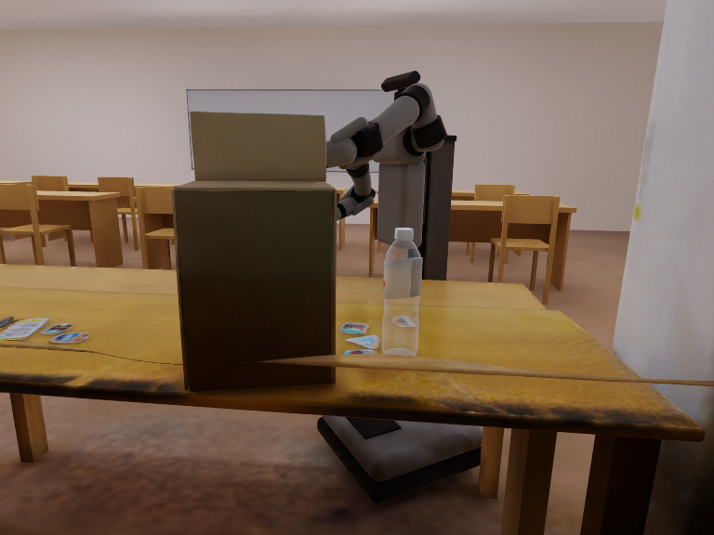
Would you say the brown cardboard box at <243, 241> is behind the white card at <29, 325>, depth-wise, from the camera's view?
no

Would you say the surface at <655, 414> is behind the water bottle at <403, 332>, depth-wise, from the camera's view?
no

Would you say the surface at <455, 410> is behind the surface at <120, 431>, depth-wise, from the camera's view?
no

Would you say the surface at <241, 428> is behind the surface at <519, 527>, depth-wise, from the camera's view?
yes

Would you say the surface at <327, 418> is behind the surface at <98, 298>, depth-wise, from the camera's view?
yes

